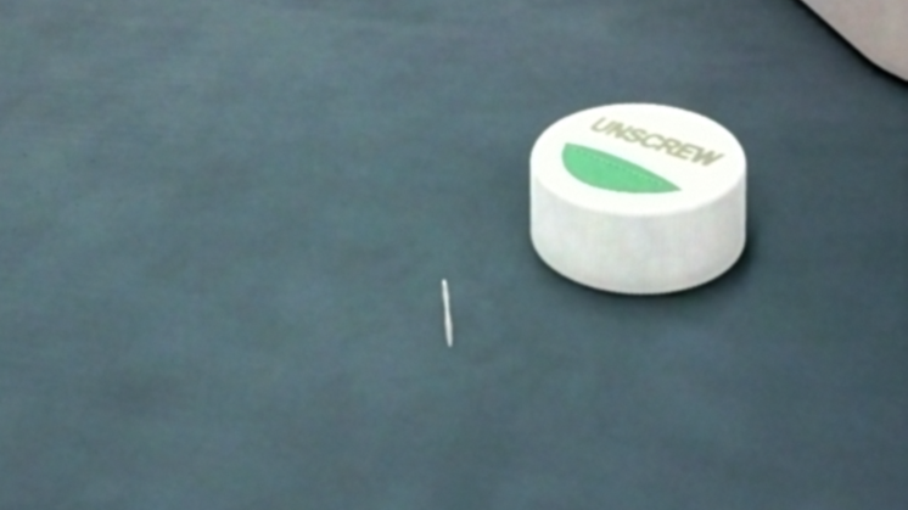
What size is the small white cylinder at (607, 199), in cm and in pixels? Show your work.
Real span: about 3.0 cm
Edge pixels: (530, 199), (744, 199)
Apparent span = 744 - 530 = 214 px
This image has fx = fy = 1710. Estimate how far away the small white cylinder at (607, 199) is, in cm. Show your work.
Depth = focal length * real span / apparent span = 1710 * 3.0 / 214 = 24.0 cm
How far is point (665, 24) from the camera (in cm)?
31.3
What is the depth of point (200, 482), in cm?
21.4
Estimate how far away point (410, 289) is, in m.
0.247
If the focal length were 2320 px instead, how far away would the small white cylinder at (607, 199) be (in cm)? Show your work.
Depth = focal length * real span / apparent span = 2320 * 3.0 / 214 = 32.5 cm
